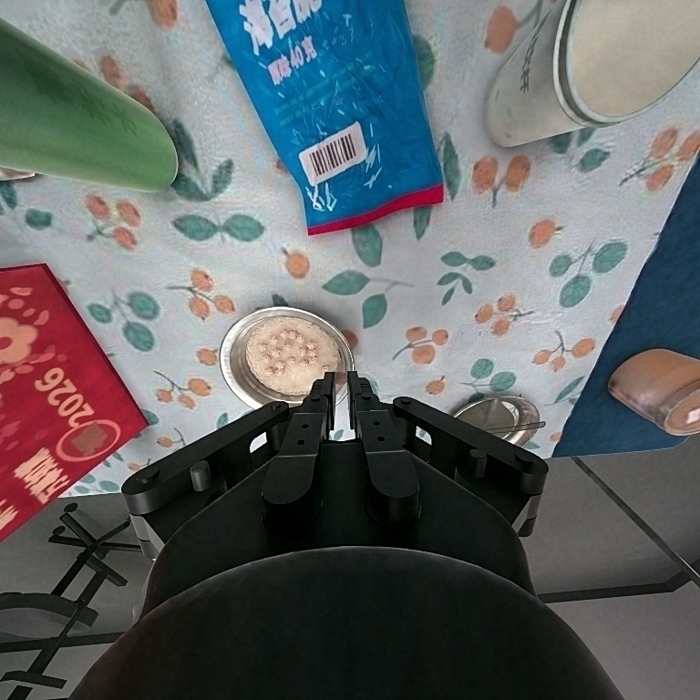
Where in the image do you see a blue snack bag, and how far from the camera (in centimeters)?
(371,133), 16.1 centimeters

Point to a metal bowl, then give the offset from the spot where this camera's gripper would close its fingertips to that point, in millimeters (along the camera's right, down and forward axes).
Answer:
(258, 393), offset (-98, 23, 109)

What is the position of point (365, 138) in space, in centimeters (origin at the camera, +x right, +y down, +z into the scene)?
(1.1, -14.8, 16.1)

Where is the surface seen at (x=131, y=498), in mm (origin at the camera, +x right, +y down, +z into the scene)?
(-59, 40, 63)

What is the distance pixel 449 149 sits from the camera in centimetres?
18.8

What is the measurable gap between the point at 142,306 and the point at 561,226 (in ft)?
1.381

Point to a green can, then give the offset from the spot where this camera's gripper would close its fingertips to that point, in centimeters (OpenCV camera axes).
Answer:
(77,140), offset (-12.8, -12.8, -4.0)

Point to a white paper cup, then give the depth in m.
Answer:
(532, 81), 0.128 m

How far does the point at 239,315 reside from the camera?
246 mm

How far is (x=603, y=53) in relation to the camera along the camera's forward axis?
0.142m

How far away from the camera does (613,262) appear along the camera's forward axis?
0.770 feet

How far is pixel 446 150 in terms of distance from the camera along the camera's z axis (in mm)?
188

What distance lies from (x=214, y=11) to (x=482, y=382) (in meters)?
0.393

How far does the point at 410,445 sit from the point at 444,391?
0.730ft

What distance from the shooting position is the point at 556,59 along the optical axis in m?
0.111

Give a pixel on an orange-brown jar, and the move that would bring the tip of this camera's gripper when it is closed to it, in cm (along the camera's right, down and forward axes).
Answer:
(649, 388), offset (35.3, 1.9, 11.4)

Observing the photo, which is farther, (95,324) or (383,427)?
(95,324)

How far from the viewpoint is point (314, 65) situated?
0.469 feet

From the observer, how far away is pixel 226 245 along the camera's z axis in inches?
8.43

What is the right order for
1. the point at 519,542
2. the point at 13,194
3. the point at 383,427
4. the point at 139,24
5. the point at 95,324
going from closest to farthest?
the point at 519,542, the point at 383,427, the point at 139,24, the point at 13,194, the point at 95,324

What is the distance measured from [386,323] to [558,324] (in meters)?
0.201
